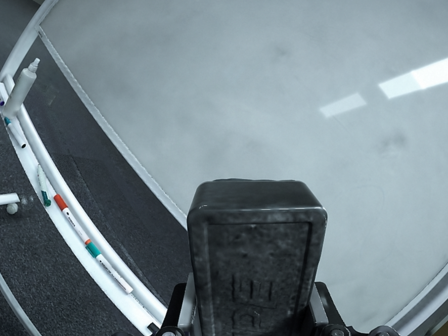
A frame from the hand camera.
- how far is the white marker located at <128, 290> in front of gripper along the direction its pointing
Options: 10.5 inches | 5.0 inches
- 10.5 inches
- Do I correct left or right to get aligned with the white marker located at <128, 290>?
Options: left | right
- left
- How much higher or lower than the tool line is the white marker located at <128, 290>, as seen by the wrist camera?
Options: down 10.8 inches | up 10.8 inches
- down 10.8 inches
